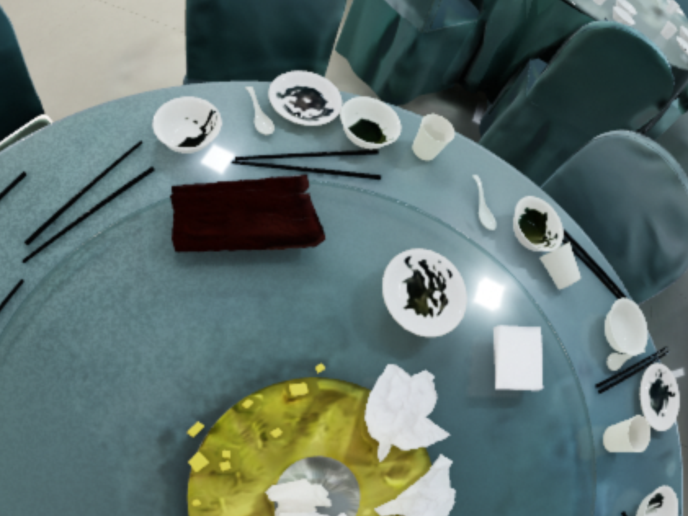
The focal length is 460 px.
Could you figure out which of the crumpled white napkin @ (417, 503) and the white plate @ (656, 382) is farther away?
The white plate
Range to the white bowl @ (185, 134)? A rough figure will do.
0.75 m
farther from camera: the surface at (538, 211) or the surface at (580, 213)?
The surface at (580, 213)
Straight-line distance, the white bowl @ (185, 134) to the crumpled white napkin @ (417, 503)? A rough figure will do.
0.69 m
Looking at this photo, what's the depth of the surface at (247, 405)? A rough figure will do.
0.58 m
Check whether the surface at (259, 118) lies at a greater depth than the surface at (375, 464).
Yes
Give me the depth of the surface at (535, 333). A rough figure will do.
0.72 m
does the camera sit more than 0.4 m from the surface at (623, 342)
Yes
